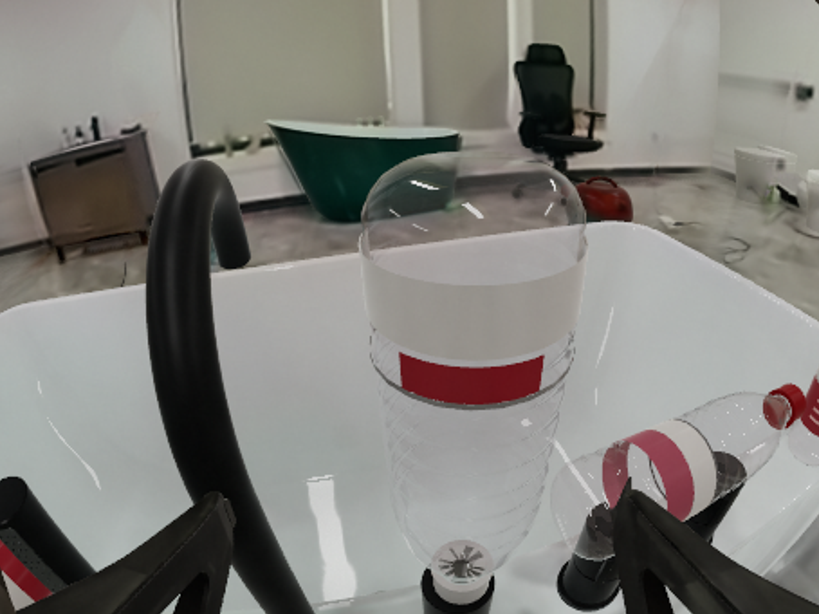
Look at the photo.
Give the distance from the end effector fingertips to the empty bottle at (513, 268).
61 millimeters.
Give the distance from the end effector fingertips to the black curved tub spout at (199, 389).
79 millimeters.
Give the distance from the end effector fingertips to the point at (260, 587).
121 millimeters.
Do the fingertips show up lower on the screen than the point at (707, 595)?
No.
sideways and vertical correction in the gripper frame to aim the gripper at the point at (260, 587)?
Left: 70 millimeters / down: 95 millimeters.
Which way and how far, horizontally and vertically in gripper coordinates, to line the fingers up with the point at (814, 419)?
Right: 372 millimeters / down: 157 millimeters.
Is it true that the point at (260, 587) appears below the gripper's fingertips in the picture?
Yes.
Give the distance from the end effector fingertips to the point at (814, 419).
437 millimeters.
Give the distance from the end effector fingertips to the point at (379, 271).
60 millimeters.
